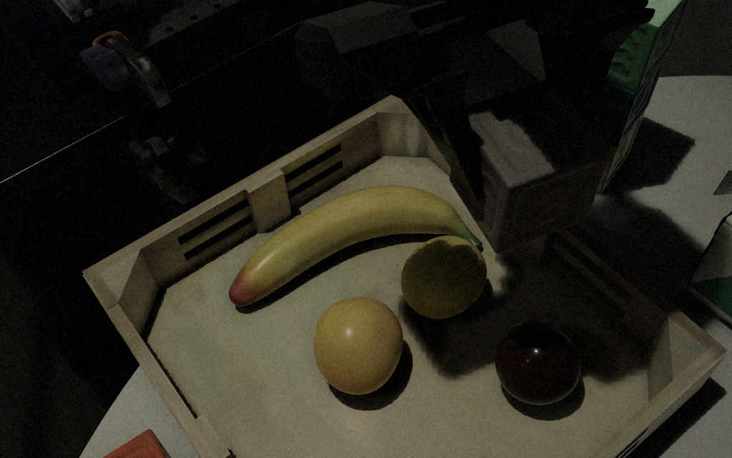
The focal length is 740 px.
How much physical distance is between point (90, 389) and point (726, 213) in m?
1.065

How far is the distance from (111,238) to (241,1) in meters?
0.897

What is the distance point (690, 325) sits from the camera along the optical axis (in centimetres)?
44.3

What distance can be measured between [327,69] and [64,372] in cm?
115.7

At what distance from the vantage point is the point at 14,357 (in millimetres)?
1303

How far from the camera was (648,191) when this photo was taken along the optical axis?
0.571 metres

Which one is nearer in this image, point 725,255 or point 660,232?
point 725,255

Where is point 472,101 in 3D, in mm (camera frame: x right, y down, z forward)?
(236, -283, 1642)

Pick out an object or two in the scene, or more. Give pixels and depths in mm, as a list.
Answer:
- grey block (531, 167): 330 mm
- dark fruit (524, 365): 435 mm
- yellow banana (280, 265): 505 mm
- yellow-orange fruit (359, 339): 438 mm

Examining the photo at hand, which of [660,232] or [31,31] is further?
[31,31]

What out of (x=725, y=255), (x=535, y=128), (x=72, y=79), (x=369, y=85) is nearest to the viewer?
(x=369, y=85)

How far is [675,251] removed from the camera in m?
0.538

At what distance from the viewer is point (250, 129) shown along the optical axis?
1.615 m

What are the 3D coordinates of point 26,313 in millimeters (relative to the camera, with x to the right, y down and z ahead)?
(-626, 155, 1357)

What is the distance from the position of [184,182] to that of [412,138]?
9.41 inches

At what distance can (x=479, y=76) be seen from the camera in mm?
1689

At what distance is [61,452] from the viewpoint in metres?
1.198

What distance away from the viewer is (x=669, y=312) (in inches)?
17.69
